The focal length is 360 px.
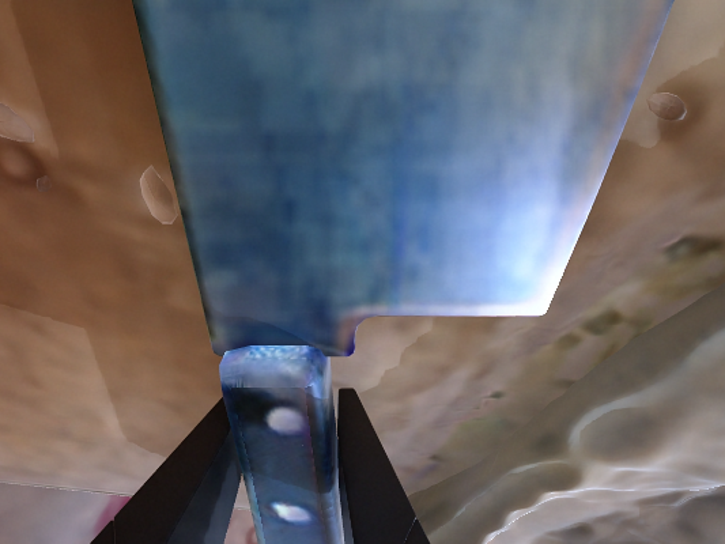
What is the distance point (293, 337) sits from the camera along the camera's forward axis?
6.9 cm

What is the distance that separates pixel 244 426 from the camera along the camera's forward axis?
6.9 centimetres

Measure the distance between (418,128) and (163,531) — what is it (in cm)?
7.2

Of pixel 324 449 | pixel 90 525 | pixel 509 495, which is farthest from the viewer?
pixel 90 525

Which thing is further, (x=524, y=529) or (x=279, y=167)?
(x=524, y=529)

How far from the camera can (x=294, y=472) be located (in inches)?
3.01

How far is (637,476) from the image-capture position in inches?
3.74

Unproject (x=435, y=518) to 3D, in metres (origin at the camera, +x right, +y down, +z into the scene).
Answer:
(0.021, 0.073, 0.108)

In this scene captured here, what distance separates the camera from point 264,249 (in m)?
0.06

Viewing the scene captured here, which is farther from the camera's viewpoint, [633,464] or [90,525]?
[90,525]

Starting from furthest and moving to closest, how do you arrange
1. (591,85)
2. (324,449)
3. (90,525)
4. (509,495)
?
(90,525)
(509,495)
(324,449)
(591,85)

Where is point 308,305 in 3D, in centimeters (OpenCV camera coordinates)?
(-1.0, 0.6, 6.5)

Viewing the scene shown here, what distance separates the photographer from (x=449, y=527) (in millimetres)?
105

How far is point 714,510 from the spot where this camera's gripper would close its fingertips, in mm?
131

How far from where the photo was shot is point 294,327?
0.07 meters

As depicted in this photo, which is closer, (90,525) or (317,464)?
(317,464)

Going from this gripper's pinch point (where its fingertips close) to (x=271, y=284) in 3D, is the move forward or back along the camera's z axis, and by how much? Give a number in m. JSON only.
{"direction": "back", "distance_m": 0.028}

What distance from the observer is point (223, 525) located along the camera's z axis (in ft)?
0.24

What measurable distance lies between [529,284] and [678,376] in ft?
0.13

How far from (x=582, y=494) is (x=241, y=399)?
97 mm

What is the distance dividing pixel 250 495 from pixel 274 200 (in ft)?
0.23

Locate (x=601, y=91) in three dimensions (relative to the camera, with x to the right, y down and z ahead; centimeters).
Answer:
(3.3, -2.5, 5.1)

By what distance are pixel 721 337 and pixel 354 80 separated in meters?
0.08

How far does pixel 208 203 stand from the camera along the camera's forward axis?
5.6cm

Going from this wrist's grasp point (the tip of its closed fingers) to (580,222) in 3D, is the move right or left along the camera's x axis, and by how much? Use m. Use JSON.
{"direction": "right", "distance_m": 0.054}

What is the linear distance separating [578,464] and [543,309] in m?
0.05

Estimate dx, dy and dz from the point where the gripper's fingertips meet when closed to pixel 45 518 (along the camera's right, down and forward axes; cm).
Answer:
(-20.8, 14.4, 15.4)
